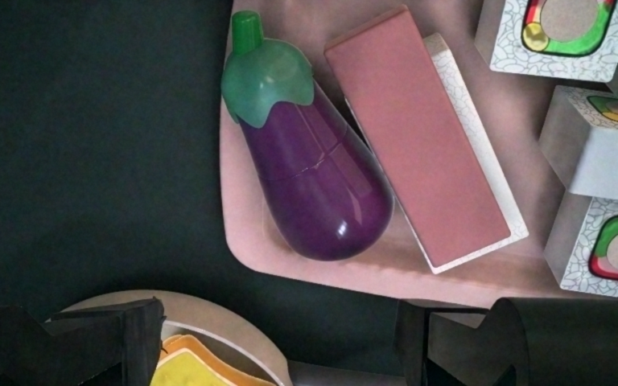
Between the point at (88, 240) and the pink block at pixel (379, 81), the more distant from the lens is the point at (88, 240).
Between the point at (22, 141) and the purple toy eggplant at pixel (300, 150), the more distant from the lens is the point at (22, 141).
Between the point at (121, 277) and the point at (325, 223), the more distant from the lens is the point at (121, 277).
